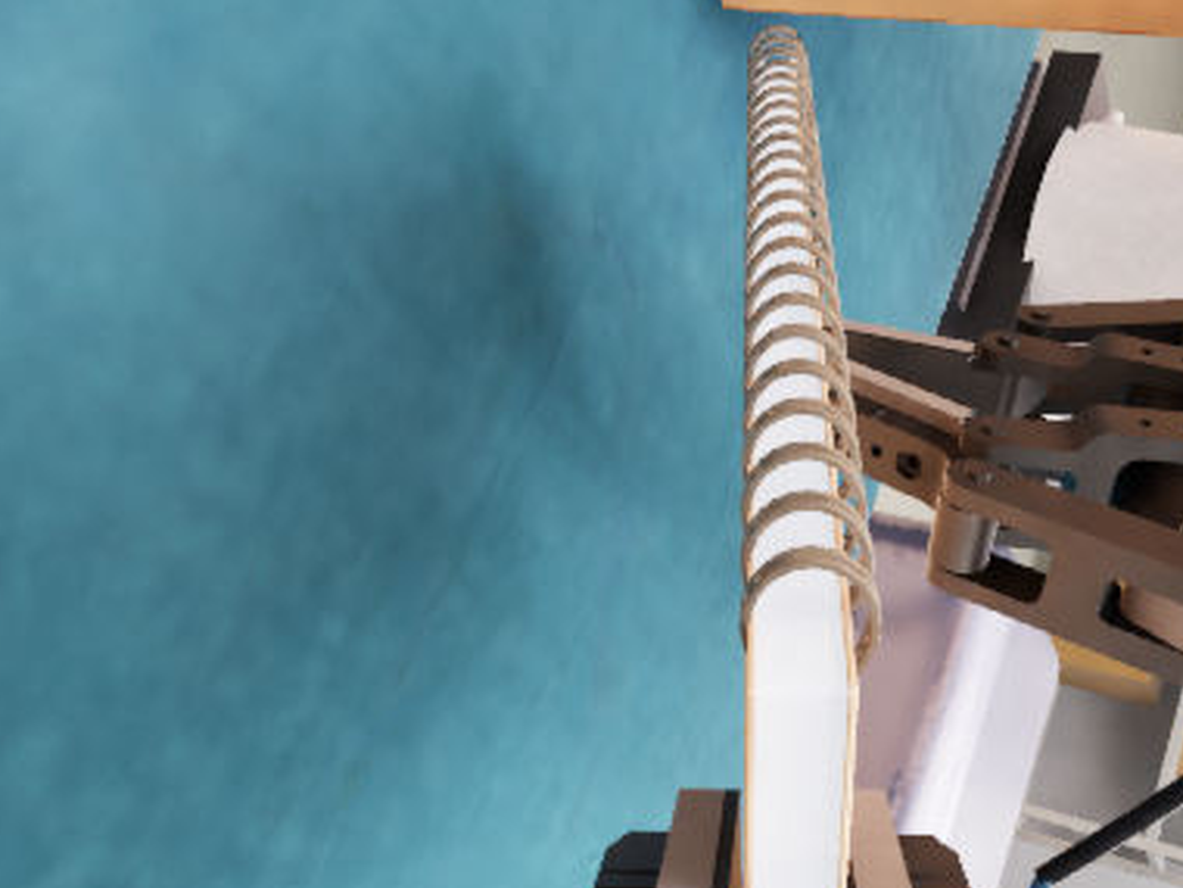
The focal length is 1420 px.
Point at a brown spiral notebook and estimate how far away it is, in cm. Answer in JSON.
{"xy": [795, 478], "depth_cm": 14.6}
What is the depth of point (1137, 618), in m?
0.264
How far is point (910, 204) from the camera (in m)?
0.573
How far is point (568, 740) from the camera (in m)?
0.410
